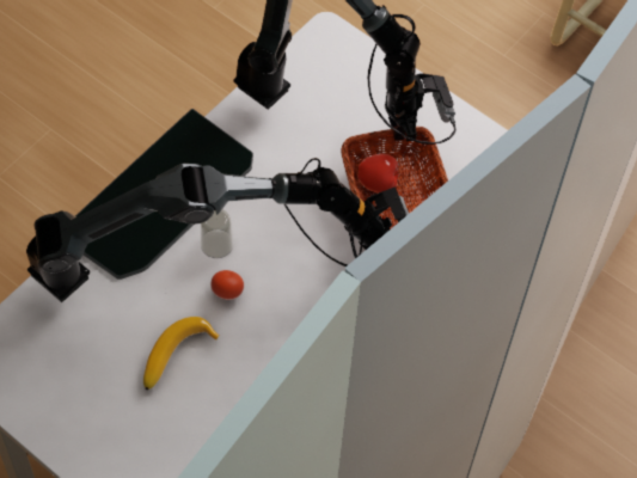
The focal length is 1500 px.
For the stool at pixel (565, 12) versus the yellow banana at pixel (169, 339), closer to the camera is the yellow banana.
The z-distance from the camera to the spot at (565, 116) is 1.82 m.
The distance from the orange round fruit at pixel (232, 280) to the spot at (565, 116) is 1.21 m.
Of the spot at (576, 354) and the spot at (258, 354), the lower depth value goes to the spot at (258, 354).
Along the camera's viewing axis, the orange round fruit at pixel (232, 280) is 2.91 m out.
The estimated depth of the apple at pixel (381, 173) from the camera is 2.99 m.
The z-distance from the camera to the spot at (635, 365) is 3.74 m.
